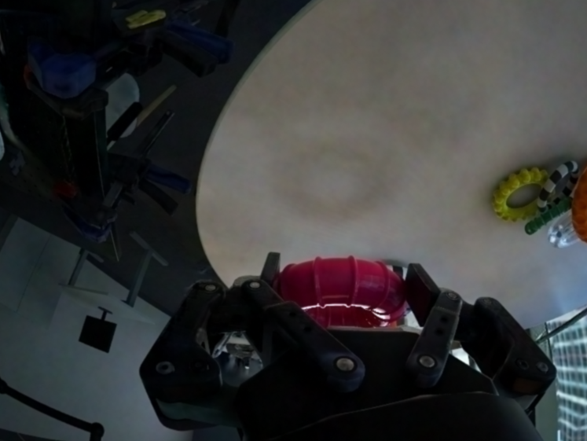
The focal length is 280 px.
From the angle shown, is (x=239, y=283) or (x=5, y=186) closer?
(x=239, y=283)

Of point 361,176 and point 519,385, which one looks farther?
point 361,176

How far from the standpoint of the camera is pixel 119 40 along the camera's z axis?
18.0 centimetres

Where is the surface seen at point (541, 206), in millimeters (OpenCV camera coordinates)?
(217, -13, 182)

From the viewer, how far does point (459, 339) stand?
0.366 ft

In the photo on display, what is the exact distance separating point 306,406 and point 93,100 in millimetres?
242

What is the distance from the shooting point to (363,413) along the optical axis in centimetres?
3.8

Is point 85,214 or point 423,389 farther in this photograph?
point 85,214

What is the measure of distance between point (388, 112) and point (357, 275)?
111 mm

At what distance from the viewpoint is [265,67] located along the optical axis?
0.522ft

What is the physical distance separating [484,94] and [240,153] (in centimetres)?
18.8

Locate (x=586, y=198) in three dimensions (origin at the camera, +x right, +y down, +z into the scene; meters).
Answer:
(0.254, -0.020, 0.150)

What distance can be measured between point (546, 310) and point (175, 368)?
2.530 ft

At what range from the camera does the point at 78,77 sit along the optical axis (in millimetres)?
139

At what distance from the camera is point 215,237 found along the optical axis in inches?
13.02

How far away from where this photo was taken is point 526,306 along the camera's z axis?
1.427 feet

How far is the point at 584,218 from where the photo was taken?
15.6 centimetres
